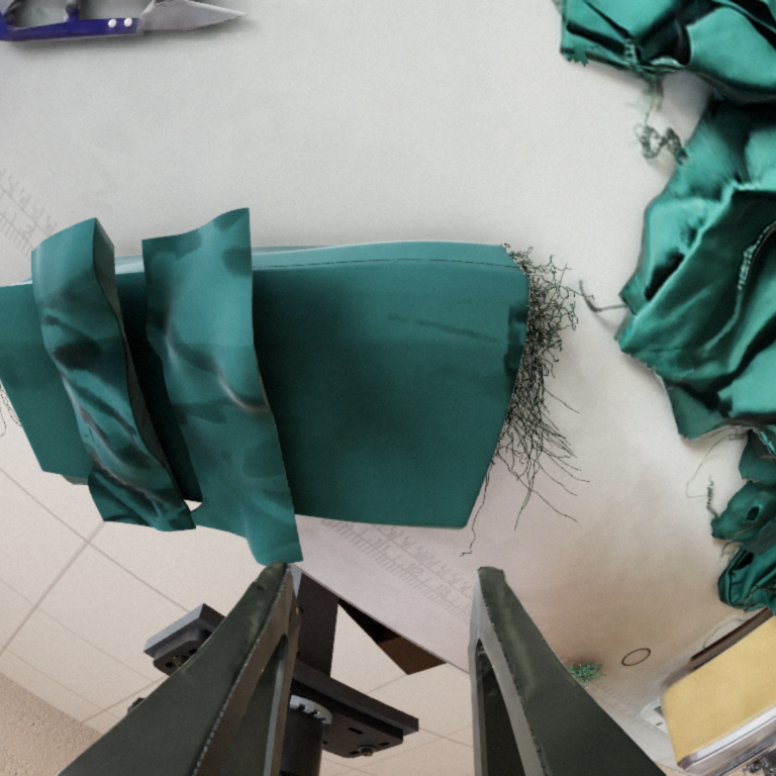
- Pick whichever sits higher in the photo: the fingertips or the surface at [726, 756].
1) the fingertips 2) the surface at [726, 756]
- 1
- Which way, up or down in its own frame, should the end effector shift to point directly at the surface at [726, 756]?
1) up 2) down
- 2
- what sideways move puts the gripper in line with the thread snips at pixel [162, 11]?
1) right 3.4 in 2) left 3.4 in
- 2
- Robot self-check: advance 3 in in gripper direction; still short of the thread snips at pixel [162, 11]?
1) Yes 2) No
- 1
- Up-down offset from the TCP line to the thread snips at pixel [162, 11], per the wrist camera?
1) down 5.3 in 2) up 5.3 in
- 2
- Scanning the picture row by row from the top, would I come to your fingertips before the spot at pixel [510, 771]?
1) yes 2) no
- 1
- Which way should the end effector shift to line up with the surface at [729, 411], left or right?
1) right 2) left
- 1
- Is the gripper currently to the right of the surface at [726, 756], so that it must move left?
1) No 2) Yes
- 1
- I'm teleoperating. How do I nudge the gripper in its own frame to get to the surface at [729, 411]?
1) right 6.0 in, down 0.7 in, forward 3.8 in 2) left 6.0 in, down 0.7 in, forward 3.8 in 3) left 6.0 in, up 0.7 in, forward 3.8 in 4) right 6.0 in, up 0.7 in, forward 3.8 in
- 1
